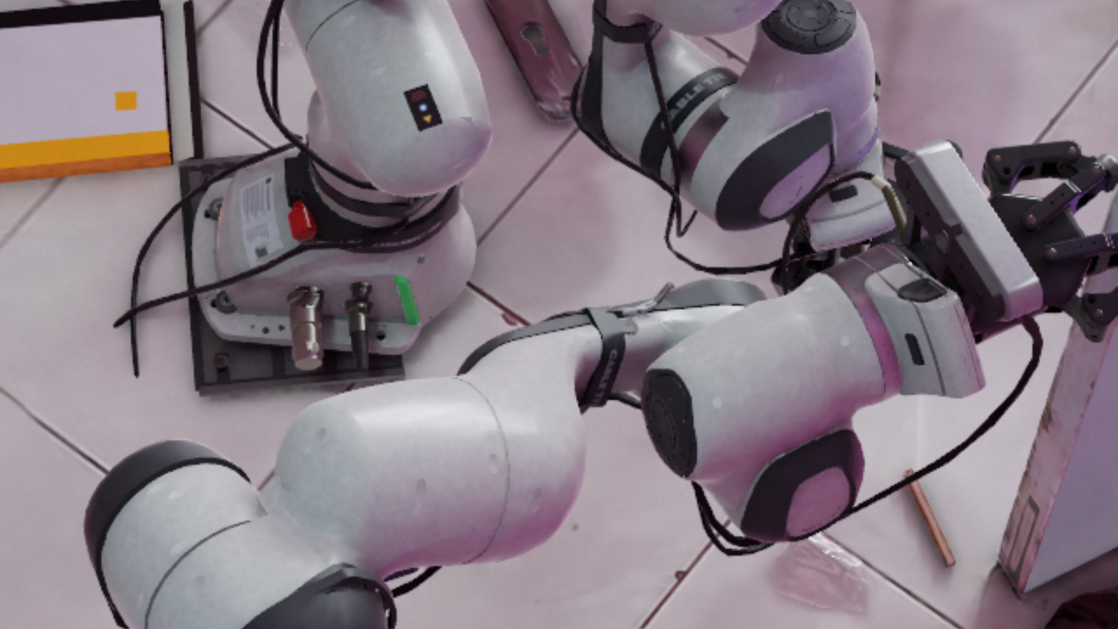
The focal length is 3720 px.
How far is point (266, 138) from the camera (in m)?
3.034
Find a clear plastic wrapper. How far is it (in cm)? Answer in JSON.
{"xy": [795, 566], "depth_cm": 285.2}
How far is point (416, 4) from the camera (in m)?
2.607
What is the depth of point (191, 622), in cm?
207.2
